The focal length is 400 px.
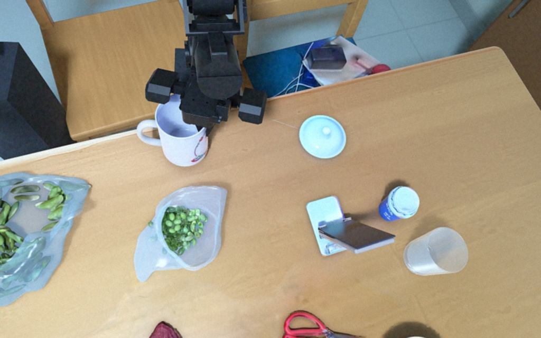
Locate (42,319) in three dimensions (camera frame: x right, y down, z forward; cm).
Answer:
(-37.5, 24.7, 65.4)

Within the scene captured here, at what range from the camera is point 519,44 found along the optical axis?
4.409 feet

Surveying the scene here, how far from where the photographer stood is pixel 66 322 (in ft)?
2.157

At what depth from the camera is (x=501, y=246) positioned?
814 mm

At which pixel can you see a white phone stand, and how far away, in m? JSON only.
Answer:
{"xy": [330, 205], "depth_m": 0.789}

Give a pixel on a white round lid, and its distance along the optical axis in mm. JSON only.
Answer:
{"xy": [316, 135], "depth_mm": 822}

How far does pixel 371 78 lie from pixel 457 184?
0.304 metres

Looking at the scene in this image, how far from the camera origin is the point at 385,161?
2.785 ft

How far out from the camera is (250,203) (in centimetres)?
77.5

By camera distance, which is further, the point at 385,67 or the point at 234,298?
the point at 385,67

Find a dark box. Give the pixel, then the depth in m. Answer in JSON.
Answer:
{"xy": [333, 62], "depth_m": 1.207}

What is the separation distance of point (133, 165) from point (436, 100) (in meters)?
0.687

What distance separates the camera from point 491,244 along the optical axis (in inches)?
32.02

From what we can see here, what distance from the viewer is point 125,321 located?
670 millimetres

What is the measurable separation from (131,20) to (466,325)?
1215 millimetres

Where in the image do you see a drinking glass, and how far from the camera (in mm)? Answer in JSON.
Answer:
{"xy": [435, 252], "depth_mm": 770}

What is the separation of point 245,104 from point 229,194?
22.2 centimetres

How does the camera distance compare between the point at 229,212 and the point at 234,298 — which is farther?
the point at 229,212

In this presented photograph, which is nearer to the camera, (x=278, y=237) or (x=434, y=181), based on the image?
(x=278, y=237)

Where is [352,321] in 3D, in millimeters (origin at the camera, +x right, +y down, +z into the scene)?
(149, 277, 720)

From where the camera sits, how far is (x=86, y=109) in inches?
44.12
